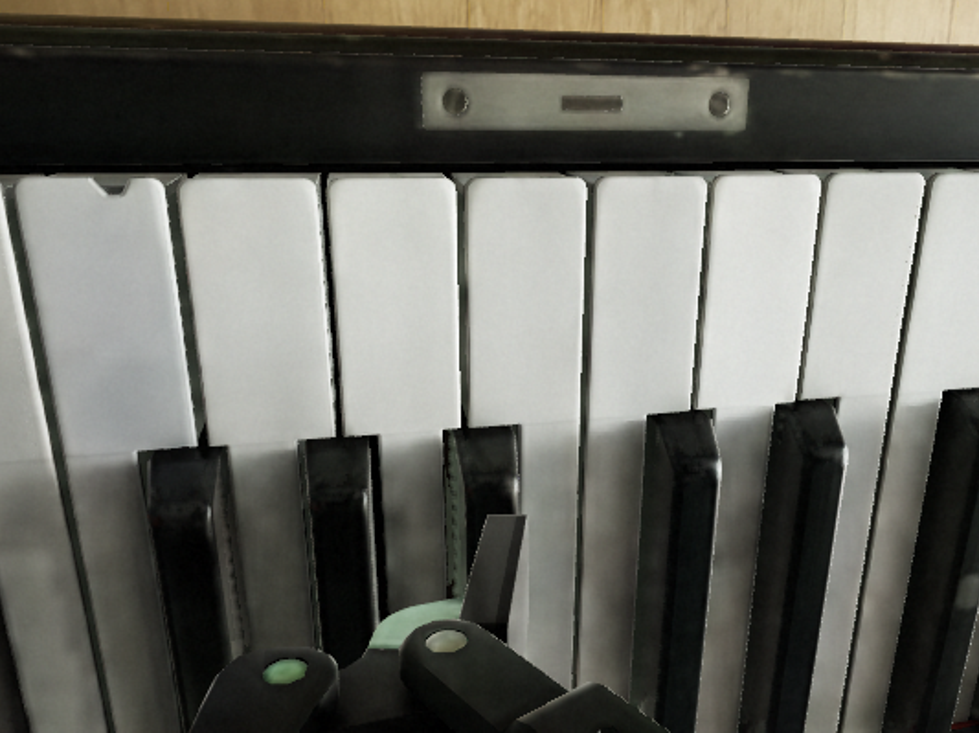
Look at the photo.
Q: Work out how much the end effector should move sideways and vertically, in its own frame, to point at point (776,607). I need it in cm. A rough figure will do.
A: Right 1 cm, then down 3 cm
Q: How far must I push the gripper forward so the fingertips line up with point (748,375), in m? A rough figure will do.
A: 0.02 m
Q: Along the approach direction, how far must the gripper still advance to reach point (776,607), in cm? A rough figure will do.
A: 2 cm
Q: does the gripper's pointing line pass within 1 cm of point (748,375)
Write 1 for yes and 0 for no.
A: 0
